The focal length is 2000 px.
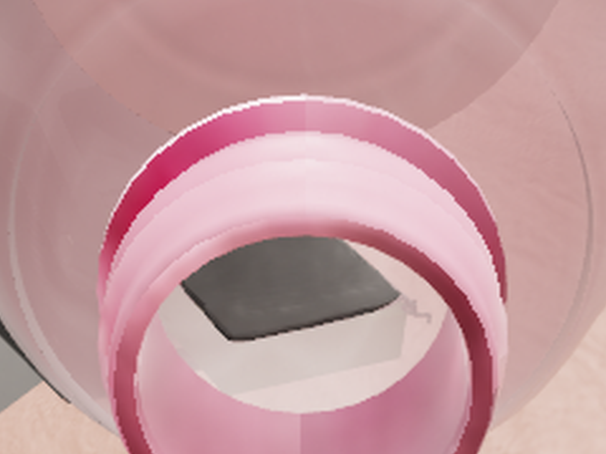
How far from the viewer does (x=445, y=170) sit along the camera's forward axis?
13.7cm

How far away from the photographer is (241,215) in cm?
12.4

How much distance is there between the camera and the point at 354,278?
23.8cm

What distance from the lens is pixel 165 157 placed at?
137mm

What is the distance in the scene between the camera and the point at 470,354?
12.7 centimetres
